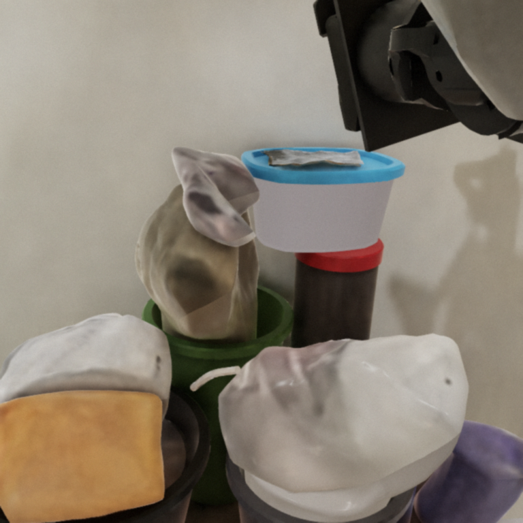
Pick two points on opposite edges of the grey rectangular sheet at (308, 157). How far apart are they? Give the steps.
Physical span ≈ 9.4 cm
Edge pixels: (269, 157), (360, 157)
Apparent span = 360 - 269 = 91 px
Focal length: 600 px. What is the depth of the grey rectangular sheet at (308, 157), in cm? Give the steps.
Distance = focal length · physical span / apparent span = 600 · 9.4 / 91 = 62.0 cm
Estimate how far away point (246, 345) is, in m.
0.56
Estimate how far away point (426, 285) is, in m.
0.74
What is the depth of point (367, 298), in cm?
62.2
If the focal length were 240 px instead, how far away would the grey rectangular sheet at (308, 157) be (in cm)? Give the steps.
Distance = focal length · physical span / apparent span = 240 · 9.4 / 91 = 24.8 cm
